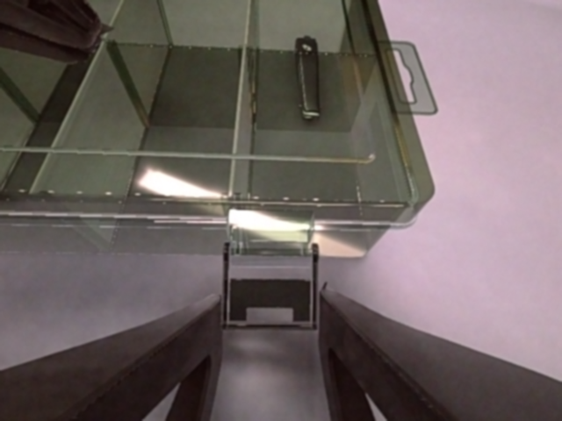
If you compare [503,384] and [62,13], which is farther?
[62,13]

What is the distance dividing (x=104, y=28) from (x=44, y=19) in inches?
0.75

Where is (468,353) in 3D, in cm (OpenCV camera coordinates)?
(2.4, 1.9, 4.0)

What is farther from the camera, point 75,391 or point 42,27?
point 42,27

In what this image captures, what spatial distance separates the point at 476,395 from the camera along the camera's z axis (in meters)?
0.029

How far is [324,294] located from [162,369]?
0.048m

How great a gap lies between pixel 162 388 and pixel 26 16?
94 mm

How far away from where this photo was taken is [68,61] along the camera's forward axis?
3.58 inches

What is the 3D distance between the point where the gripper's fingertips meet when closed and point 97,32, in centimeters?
9.9

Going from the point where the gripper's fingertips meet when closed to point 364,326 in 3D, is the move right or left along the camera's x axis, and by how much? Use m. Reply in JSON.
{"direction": "right", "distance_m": 0.017}

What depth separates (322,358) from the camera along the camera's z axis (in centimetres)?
8.2

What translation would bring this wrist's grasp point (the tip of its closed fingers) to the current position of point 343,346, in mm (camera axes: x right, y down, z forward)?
(15, -4, -34)

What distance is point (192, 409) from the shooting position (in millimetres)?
69

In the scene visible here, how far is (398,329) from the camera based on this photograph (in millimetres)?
50

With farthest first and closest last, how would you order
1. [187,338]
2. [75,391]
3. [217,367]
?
[217,367] → [187,338] → [75,391]

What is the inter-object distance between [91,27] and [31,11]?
0.050 feet

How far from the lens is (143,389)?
40mm

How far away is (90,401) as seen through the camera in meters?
0.030

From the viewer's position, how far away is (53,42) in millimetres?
86

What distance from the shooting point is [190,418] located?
0.221 ft

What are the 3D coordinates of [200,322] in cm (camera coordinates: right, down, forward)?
(-1.7, 2.3, 6.4)

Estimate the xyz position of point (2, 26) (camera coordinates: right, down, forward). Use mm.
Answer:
(-71, -47, 78)

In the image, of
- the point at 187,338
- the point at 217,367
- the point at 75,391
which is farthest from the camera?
the point at 217,367

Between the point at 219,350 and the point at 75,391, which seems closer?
the point at 75,391

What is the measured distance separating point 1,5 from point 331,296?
0.107m
